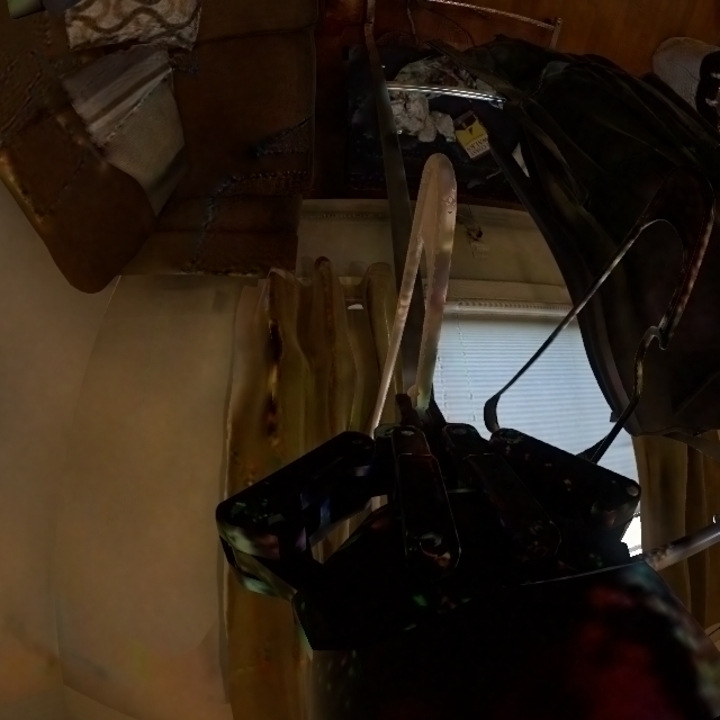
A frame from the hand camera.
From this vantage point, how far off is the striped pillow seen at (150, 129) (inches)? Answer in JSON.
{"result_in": 30.8}

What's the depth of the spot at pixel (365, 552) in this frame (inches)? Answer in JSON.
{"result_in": 2.8}

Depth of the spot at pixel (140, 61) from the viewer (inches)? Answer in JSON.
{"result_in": 22.8}

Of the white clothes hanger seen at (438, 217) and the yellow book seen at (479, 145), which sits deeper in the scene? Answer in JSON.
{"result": "yellow book"}

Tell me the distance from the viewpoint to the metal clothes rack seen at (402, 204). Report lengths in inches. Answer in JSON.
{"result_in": 13.4}

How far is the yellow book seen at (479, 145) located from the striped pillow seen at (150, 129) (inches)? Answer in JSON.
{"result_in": 42.2}

